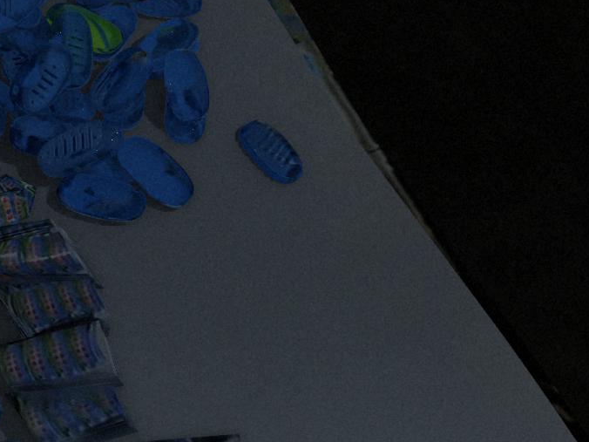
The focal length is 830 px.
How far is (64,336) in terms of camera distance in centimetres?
90.8

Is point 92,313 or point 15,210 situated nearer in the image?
point 92,313

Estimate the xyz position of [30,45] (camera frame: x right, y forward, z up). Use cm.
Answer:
(-37.8, 118.2, 25.1)

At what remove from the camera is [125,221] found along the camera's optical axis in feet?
3.450

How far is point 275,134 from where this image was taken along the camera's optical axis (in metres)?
1.162

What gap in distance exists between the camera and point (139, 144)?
109.5 cm

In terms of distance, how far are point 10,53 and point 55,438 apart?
0.537 m

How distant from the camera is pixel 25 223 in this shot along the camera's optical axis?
972mm

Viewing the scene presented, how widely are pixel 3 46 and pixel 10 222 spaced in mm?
259

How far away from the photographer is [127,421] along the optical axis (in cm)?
90.5

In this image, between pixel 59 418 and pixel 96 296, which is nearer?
pixel 59 418

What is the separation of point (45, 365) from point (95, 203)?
25.6 centimetres

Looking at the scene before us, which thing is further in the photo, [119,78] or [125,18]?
[125,18]

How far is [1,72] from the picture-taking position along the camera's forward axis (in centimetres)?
115.7

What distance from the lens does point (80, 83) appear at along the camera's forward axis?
114.9 cm

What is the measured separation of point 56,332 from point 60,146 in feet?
0.844

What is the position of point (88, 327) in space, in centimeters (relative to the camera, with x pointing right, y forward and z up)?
(-22.9, 91.7, -11.8)

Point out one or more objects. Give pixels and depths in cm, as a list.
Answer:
- dish [274,157]: 114.0 cm
